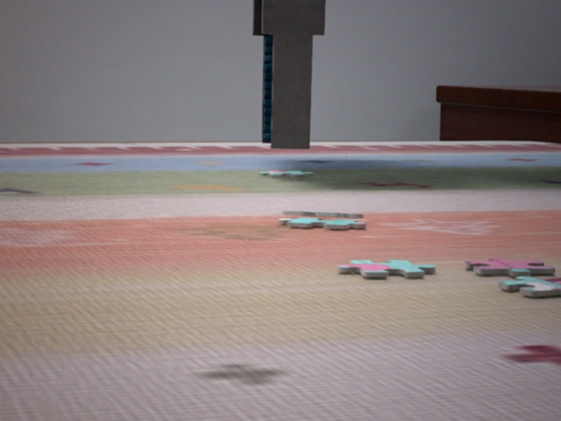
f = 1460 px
**Which is at less depth: the spot at pixel (163, 107) or the spot at pixel (505, 226)? Answer in a sentence.**
Of the two, the spot at pixel (163, 107) and the spot at pixel (505, 226), the one nearest the camera is the spot at pixel (505, 226).

**Compare the depth of the spot at pixel (500, 5) and the spot at pixel (163, 213); which is closer to the camera? Answer in a sentence.**
Checking the spot at pixel (500, 5) against the spot at pixel (163, 213), the one with less depth is the spot at pixel (163, 213).

**am i right that the spot at pixel (380, 120) is further from camera than the spot at pixel (303, 43)
Answer yes or no.**
Yes.

**From where this photo was taken, how far away is the spot at pixel (184, 12)? Tell me briefly.**
The spot at pixel (184, 12) sits 1.71 m from the camera.

**Can you estimate how far the spot at pixel (505, 226) is from the spot at pixel (163, 213)? Answer in a sentence.**
A straight line from the spot at pixel (163, 213) to the spot at pixel (505, 226) would be 0.12 m long.

